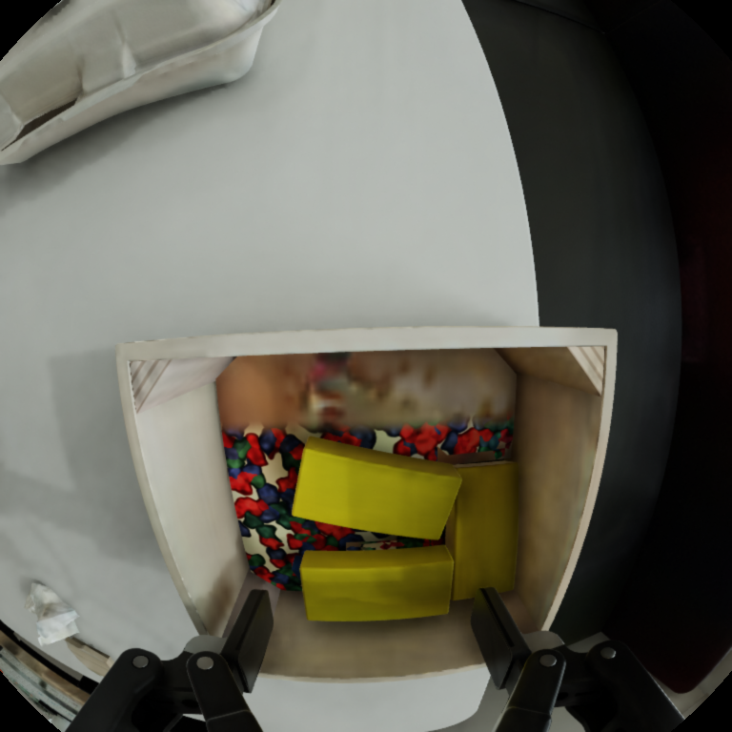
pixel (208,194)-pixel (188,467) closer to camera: pixel (188,467)
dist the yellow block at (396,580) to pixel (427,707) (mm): 228
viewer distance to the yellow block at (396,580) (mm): 108
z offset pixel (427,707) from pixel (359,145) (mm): 51
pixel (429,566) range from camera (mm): 108
